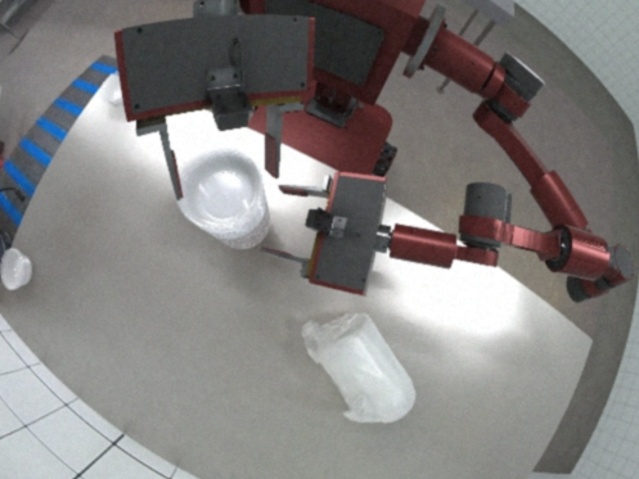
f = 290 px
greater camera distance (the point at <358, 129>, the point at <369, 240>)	the point at <358, 129>
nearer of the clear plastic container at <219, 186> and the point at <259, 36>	the point at <259, 36>
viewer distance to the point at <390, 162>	1.315 meters
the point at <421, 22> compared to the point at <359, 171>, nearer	the point at <421, 22>
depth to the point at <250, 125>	1.091 meters
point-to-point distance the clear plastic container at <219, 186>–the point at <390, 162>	1.098 meters
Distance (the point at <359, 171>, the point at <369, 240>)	0.800 meters
